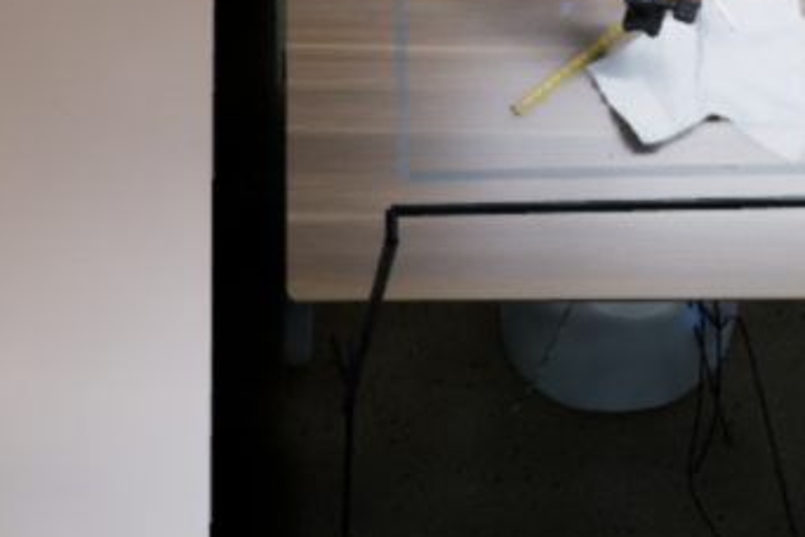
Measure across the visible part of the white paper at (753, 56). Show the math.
True span ≈ 21.4 cm
Edge pixels: (701, 55), (802, 58)
Span in the image = sqrt((802 - 701)^2 + (58 - 55)^2) = 101 px
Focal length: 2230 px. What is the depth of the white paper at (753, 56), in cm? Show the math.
Distance = focal length * true span / span in the image = 2230 * 21.4 / 101 = 472.5 cm
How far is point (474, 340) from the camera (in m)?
5.162
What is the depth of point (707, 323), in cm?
507.3
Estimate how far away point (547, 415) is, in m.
5.142
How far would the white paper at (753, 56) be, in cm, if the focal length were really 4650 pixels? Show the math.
Distance = focal length * true span / span in the image = 4650 * 21.4 / 101 = 985.2 cm
